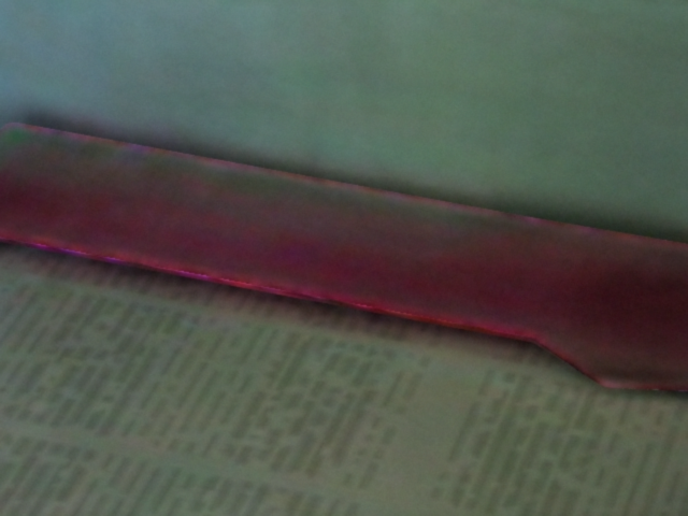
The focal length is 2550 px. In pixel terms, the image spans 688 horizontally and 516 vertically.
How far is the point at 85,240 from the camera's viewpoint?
557 mm

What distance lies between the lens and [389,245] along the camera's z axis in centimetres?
54.9

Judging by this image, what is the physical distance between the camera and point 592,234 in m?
0.546

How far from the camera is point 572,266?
540mm

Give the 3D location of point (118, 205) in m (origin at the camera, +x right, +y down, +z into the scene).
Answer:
(-0.050, -0.012, 0.564)

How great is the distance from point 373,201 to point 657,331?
0.236ft

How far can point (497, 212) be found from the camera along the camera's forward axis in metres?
0.553

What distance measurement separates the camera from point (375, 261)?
21.49 inches

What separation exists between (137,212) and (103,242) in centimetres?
1.1

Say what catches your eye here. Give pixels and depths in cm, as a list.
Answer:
- dark red comb (384, 256): 54.7 cm

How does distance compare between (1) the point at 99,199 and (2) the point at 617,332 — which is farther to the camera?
(1) the point at 99,199

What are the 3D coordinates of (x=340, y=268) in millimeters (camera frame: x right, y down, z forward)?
(-1, 2, 545)

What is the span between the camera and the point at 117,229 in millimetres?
559

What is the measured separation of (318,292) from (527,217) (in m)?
0.049

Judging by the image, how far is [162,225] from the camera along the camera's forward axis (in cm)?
55.8
